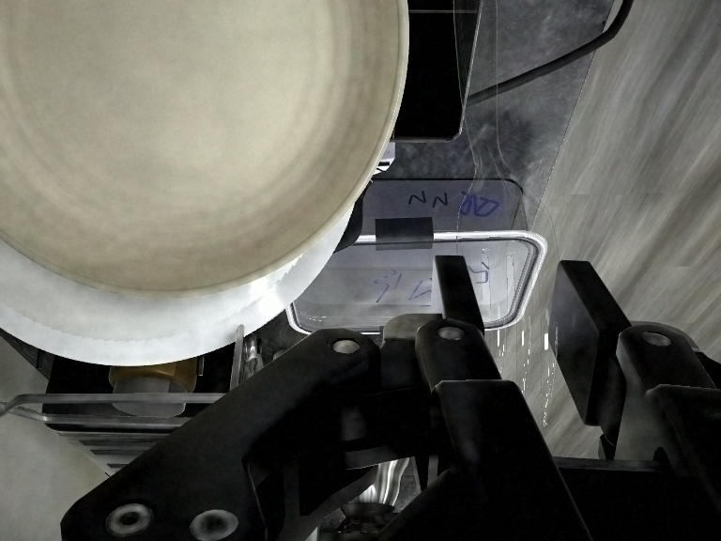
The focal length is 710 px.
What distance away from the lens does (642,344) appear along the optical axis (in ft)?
0.399

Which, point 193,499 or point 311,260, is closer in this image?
point 193,499

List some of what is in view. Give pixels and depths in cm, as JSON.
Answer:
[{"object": "dish rack", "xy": [58, 419], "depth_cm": 30.3}]

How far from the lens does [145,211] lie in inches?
13.56

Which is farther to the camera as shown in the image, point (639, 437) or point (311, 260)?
point (311, 260)

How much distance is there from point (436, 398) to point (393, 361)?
0.076 feet

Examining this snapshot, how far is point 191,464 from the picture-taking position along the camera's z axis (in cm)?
9.0

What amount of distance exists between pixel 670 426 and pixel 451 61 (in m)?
0.371

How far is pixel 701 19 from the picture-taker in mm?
1601

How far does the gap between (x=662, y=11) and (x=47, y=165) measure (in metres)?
1.583

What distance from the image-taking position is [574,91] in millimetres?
604

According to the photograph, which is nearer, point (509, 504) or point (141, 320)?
point (509, 504)

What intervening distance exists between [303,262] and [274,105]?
8.1 centimetres

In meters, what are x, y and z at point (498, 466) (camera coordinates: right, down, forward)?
(0.016, 0.023, 0.084)

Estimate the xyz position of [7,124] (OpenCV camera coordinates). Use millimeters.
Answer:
(-169, -70, 339)

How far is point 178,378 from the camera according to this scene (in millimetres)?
768

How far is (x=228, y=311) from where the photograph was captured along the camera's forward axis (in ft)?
1.161

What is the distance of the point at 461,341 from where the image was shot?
12.1 cm
